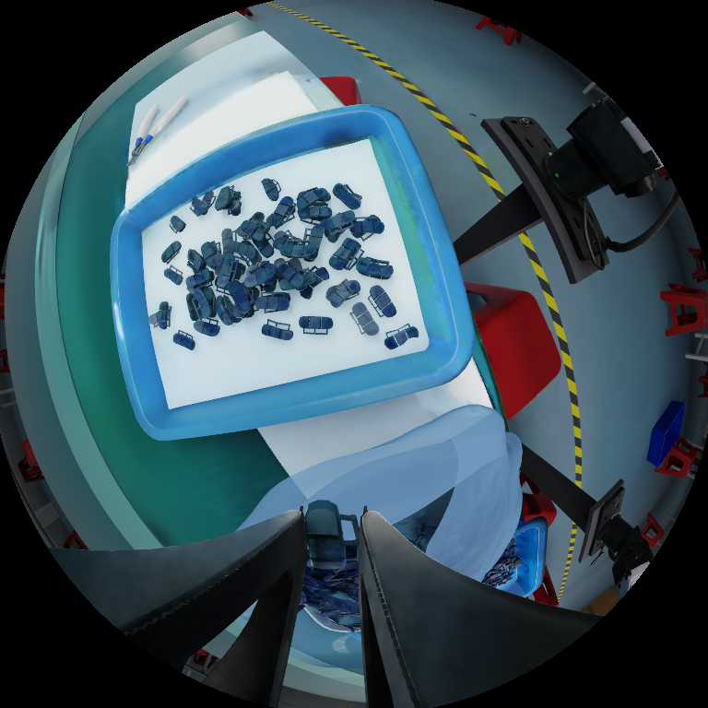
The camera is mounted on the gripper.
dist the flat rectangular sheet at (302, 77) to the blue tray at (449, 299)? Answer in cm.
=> 34.8
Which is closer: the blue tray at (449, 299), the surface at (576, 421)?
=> blue tray at (449, 299)
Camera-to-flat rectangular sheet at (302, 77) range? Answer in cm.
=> 17.6
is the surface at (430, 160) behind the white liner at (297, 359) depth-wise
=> yes
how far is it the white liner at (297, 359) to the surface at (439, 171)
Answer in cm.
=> 111.2
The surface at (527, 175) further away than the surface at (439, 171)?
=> no
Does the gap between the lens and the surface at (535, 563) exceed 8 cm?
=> yes
